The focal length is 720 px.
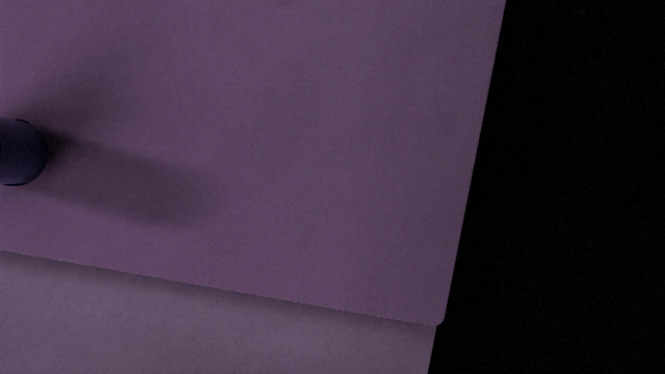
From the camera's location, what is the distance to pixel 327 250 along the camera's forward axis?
0.638 feet

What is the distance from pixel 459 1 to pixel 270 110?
6.0cm

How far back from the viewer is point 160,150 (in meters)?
0.19

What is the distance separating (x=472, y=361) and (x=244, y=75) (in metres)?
0.11

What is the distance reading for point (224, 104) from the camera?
19.0 centimetres

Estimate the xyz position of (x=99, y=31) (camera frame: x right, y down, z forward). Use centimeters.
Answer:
(-6.0, -4.0, 18.6)

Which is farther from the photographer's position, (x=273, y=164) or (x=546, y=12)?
(x=546, y=12)

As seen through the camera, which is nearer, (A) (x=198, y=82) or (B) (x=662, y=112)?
(A) (x=198, y=82)

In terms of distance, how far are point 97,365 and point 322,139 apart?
3.47 inches

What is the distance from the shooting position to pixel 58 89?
0.18 metres

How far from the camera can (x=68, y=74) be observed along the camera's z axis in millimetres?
185

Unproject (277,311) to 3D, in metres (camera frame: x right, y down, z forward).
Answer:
(-0.016, 0.035, 0.207)

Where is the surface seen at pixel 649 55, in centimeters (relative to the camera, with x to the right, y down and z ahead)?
(10.0, -4.1, 22.7)

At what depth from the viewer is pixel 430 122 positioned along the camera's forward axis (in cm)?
19.8

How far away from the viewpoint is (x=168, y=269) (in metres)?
0.19

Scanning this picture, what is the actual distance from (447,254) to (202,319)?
2.79 inches

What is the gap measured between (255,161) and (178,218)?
0.082 ft

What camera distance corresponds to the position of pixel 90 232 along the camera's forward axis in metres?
0.19

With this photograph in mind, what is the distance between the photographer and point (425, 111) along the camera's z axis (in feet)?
0.65

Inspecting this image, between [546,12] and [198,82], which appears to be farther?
[546,12]

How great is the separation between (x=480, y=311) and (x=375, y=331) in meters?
0.04
